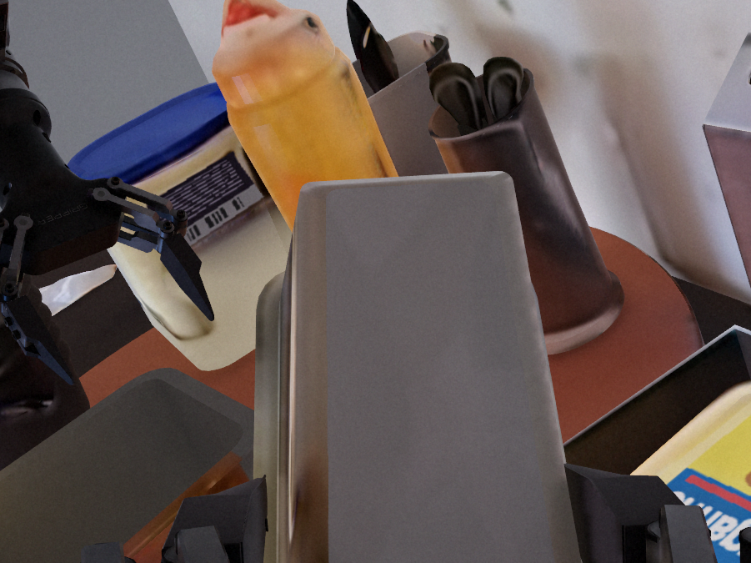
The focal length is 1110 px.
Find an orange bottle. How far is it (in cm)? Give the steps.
Pixel: (298, 140)
Edge pixels: (237, 138), (357, 75)
Apparent span = √((357 − 237)² + (138 − 75)²) = 136 px
True span ≈ 7.7 cm
Distance from the camera = focal length × true span ÷ apparent span = 1110 × 7.7 ÷ 136 = 62.8 cm
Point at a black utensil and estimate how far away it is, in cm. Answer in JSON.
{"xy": [366, 39], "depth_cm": 82.4}
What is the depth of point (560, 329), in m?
0.722
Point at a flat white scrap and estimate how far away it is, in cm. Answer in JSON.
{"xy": [68, 289], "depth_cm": 130.2}
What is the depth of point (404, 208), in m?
0.237
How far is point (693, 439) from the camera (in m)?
0.414
